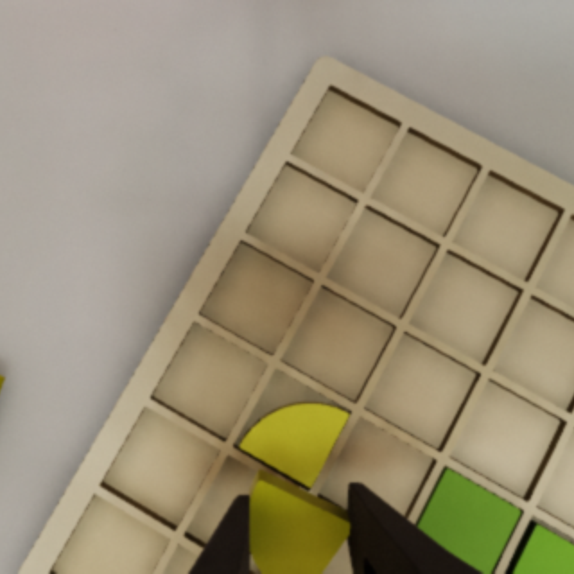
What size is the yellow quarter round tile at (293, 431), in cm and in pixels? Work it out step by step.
Real size ≈ 2.2 cm
Edge pixels: (274, 466), (311, 402)
Apparent size = √((311 − 274)² + (466 − 402)²) = 74 px
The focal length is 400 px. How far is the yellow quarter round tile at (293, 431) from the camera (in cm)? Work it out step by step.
Depth = focal length × real size ÷ apparent size = 400 × 2.2 ÷ 74 = 11.9 cm
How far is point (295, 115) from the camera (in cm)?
13.0
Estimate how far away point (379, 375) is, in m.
0.123
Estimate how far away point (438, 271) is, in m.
0.128
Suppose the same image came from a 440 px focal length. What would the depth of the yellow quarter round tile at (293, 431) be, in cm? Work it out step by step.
Depth = focal length × real size ÷ apparent size = 440 × 2.2 ÷ 74 = 13.1 cm
